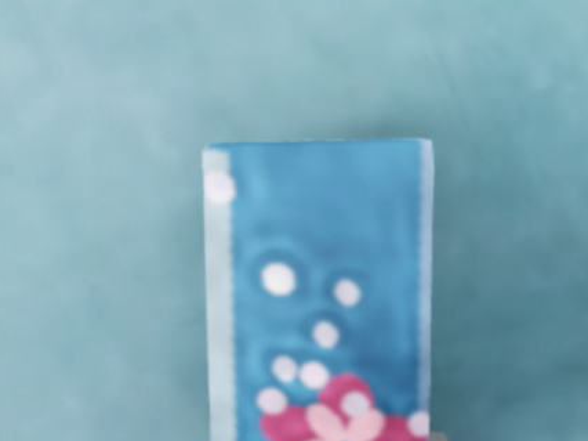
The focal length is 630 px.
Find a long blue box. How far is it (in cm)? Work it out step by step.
Location: (301, 436)
Opposite edges: (208, 372), (430, 372)
Apparent size = 430 - 208 = 222 px
True size: about 4.4 cm
Distance = focal length * true size / apparent size = 630 * 4.4 / 222 = 12.5 cm
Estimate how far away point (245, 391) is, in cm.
12.3
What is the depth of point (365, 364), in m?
0.12
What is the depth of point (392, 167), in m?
0.12
